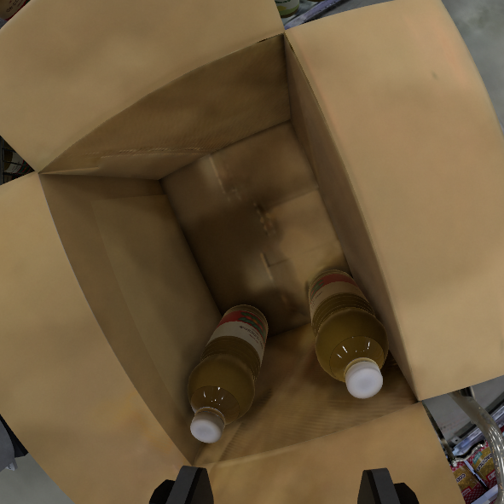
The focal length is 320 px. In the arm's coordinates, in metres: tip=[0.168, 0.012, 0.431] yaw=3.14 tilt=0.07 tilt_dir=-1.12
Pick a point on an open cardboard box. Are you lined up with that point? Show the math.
Open cardboard box: pixel (136, 252)
Where the gripper would land: (301, 280)
Gap right in the picture ≈ -0.188 m
Gap up in the picture ≈ 0.059 m
Picture right, in the arm's axes = (cos(yaw), sin(yaw)) = (cos(3.14), sin(3.14)) = (-1.000, 0.002)
Picture up, in the arm's axes = (-sin(yaw), cos(yaw)) = (-0.002, -1.000)
Move = gap right * picture right + gap up * picture up = -0.188 * (-1.000, 0.002) + 0.059 * (-0.002, -1.000) = (0.188, -0.059) m
Target = tip + move = (0.168, 0.012) + (0.188, -0.059) = (0.356, -0.047) m
Length of the move = sqrt(0.188^2 + (-0.059)^2) = 0.197 m
Lined up (within 0.02 m)? 0.197 >= 0.02, so no
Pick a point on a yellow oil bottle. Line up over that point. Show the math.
Yellow oil bottle: pixel (228, 367)
Where the gripper would land: (301, 280)
Gap right in the picture ≈ -0.073 m
Gap up in the picture ≈ -0.063 m
Picture right, in the arm's axes = (cos(yaw), sin(yaw)) = (cos(3.14), sin(3.14)) = (-1.000, 0.002)
Picture up, in the arm's axes = (-sin(yaw), cos(yaw)) = (-0.002, -1.000)
Move = gap right * picture right + gap up * picture up = -0.073 * (-1.000, 0.002) + (-0.063) * (-0.002, -1.000) = (0.073, 0.063) m
Target = tip + move = (0.168, 0.012) + (0.073, 0.063) = (0.241, 0.075) m
Length of the move = sqrt(0.073^2 + 0.063^2) = 0.096 m
Lined up to begin with (within 0.02 m)? 0.096 >= 0.02, so no
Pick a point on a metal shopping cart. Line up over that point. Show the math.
Metal shopping cart: pixel (489, 431)
Where the gripper would land: (301, 280)
Gap right in the picture ≈ 0.225 m
Gap up in the picture ≈ -0.141 m
Picture right, in the arm's axes = (cos(yaw), sin(yaw)) = (cos(3.14), sin(3.14)) = (-1.000, 0.002)
Picture up, in the arm's axes = (-sin(yaw), cos(yaw)) = (-0.002, -1.000)
Move = gap right * picture right + gap up * picture up = 0.225 * (-1.000, 0.002) + (-0.141) * (-0.002, -1.000) = (-0.225, 0.141) m
Target = tip + move = (0.168, 0.012) + (-0.225, 0.141) = (-0.057, 0.153) m
Length of the move = sqrt((-0.225)^2 + 0.141^2) = 0.266 m
Lined up to begin with (within 0.02 m)? 0.266 >= 0.02, so no
